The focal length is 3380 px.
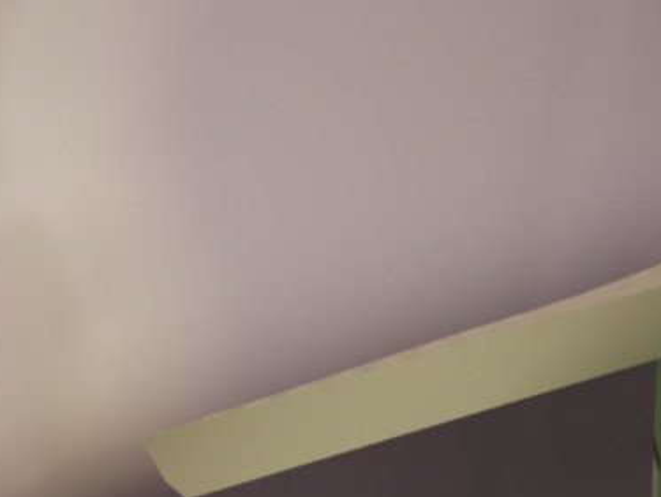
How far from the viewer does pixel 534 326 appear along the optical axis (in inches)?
22.01

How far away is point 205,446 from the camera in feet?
1.812

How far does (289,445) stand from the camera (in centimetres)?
56.2

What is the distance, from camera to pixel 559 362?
57.3 centimetres

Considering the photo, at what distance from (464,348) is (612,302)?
26 mm

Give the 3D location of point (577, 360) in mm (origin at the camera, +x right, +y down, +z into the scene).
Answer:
(42, 19, 574)

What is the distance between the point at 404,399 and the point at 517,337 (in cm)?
2.2

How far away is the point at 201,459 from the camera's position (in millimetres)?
555

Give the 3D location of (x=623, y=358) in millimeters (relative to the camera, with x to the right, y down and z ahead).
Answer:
(50, 19, 580)

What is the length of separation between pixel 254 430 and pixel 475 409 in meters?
0.043

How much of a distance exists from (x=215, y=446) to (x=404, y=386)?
0.109 feet

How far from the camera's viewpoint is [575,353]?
1.877 ft

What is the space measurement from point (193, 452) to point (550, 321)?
63 mm

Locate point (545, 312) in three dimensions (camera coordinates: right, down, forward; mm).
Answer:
(36, 11, 559)

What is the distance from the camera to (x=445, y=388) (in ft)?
1.856

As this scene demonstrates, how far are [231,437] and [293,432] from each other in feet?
0.039

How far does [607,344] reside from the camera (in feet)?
1.882

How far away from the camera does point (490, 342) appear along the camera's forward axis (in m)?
0.558
